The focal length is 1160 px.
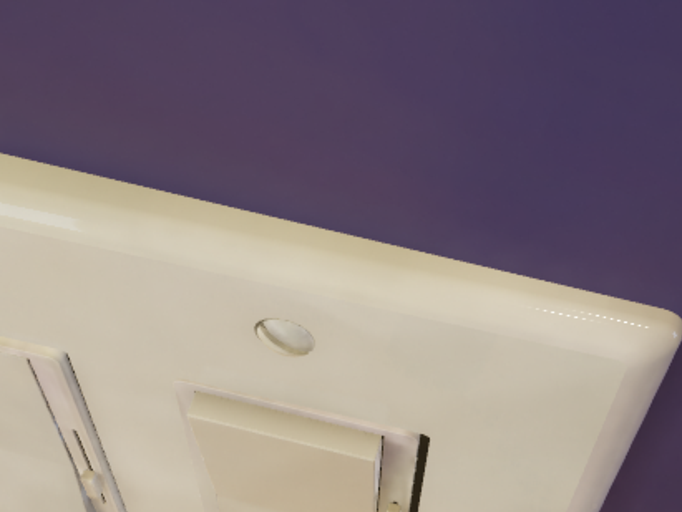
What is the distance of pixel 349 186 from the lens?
112 mm

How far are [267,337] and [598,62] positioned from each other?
0.170 ft

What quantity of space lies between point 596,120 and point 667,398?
0.141 feet

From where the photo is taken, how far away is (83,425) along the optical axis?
157 millimetres

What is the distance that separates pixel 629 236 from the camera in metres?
0.106

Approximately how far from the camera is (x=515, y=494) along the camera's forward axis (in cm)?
14.5

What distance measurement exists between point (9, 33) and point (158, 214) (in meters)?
0.023

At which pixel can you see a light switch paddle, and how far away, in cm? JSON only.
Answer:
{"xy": [10, 479], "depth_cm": 17.8}

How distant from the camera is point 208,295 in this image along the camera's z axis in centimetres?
12.5

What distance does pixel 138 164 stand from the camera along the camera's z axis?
0.119 meters

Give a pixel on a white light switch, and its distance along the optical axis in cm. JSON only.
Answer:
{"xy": [533, 395], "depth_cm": 12.4}

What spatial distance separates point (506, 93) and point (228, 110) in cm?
2.7

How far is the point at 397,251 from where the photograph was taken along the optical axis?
0.117 m

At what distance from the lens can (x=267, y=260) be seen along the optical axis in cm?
11.8

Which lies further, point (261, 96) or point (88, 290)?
point (88, 290)

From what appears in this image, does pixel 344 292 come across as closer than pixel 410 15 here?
No

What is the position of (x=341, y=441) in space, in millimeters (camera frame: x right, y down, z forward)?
(0, 22, 139)

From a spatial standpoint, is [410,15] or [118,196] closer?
[410,15]

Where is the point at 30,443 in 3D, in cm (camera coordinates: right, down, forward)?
(-4.5, 2.7, 16.7)
